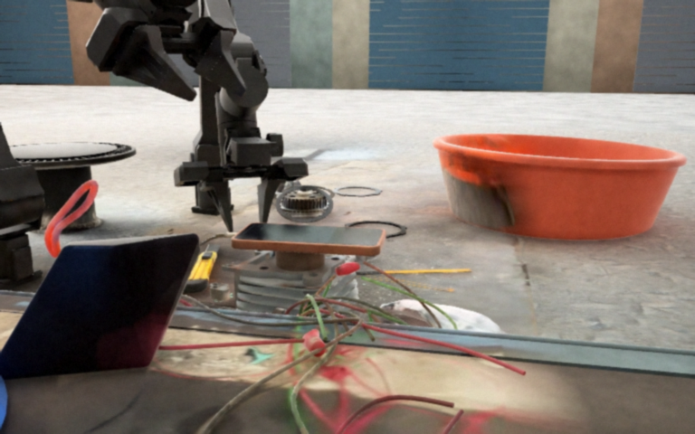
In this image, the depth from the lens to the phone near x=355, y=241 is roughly 26.5 inches.
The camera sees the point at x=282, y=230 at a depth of 28.3 inches.
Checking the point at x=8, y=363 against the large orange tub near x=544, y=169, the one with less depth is the point at x=8, y=363.
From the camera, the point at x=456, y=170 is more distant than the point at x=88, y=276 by 29.7 inches.
